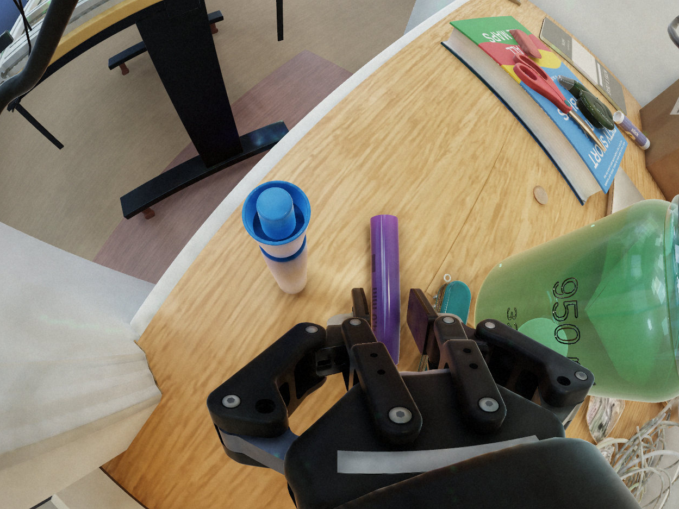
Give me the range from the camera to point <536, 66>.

224 mm

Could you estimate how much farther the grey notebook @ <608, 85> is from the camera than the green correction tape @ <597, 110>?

104 mm

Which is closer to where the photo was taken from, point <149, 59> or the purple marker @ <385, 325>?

The purple marker @ <385, 325>

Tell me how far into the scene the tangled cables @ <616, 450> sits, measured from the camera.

163 mm

